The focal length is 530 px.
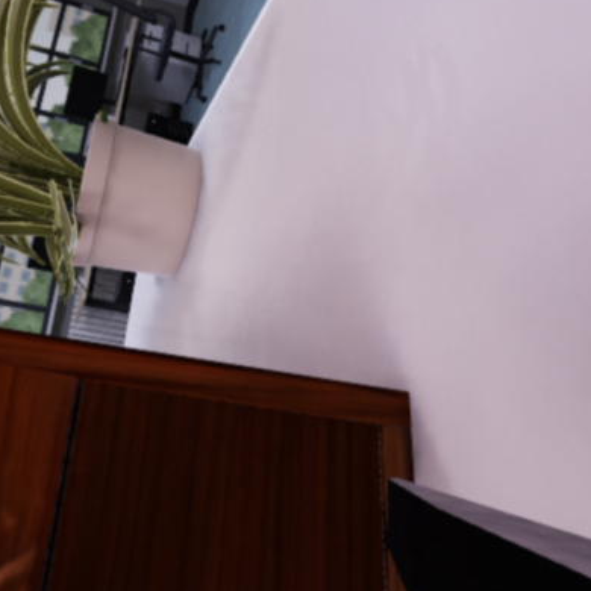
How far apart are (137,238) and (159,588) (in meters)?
0.469

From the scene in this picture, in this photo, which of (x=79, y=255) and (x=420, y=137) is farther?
(x=79, y=255)

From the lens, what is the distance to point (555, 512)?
0.148 m

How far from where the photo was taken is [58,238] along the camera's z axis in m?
0.601

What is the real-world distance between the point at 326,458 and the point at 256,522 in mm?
32

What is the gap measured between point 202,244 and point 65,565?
42.2 centimetres

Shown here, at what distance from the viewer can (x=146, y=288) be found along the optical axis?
32.69 inches

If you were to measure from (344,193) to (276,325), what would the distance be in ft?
0.300

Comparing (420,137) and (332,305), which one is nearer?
(420,137)

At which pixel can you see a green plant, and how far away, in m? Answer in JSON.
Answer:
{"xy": [132, 197], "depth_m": 0.548}

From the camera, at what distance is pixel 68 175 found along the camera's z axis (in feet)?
1.969

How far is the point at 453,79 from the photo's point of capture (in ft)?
0.711

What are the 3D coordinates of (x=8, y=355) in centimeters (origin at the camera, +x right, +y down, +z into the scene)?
(-8.5, 1.8, 14.3)

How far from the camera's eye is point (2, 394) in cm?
13.9

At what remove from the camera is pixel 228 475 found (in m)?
0.164

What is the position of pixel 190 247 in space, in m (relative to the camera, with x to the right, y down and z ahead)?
(-0.123, -0.054, 0.586)

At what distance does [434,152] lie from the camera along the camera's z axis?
8.62 inches
